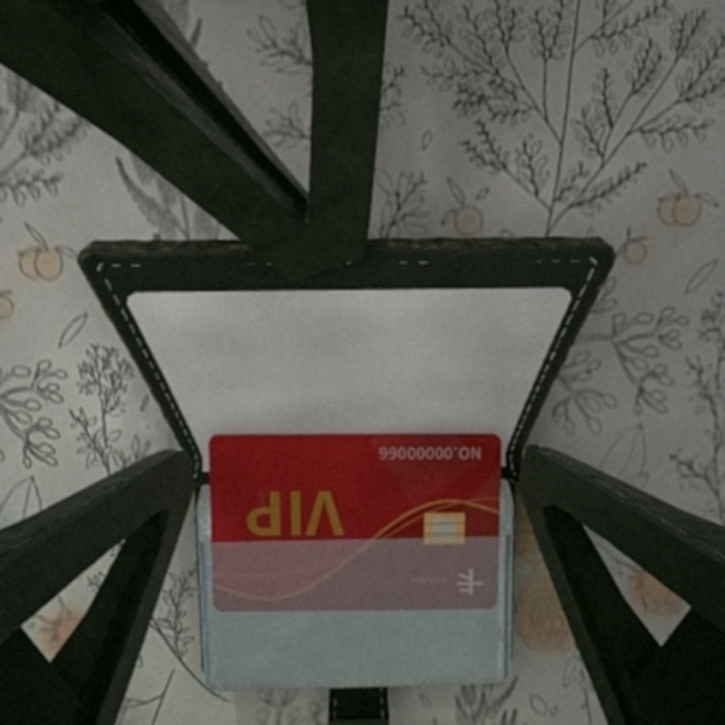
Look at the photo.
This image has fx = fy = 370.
Operator: Say how far the card holder @ (408, 606) is from the point at (251, 129).
A: 9.0 centimeters
B: 12.7 centimeters
Robot: B
Operator: Depth of the card holder @ (408, 606) from the viewer?
A: 6.6 centimeters
B: 18.1 centimeters
C: 11.0 centimeters
D: 4.0 centimeters
Robot: C
Operator: What's the camera's distance to the red card @ (347, 466)?
A: 10.7 centimeters
B: 15.0 centimeters
Robot: A
Operator: Guess how far the point at (700, 307) is from the lens.
A: 42.4 centimeters
B: 12.0 centimeters
C: 6.4 centimeters
D: 22.6 centimeters
Robot: B
Operator: If I'm looking through this camera, how far away is the point at (545, 622)?
A: 12.9 centimeters
B: 6.2 centimeters
Robot: A
Operator: For this image, determine the depth of the point at (538, 257).
A: 7.2 centimeters
B: 26.2 centimeters
C: 13.7 centimeters
D: 50.1 centimeters
Robot: A
Operator: am i right that the point at (13, 330) is further from camera than the point at (135, 295)
A: No
B: Yes
Robot: B
Operator: Tell which is farther away: the point at (251, 129) or the point at (671, 14).
A: the point at (671, 14)
B: the point at (251, 129)
Robot: A
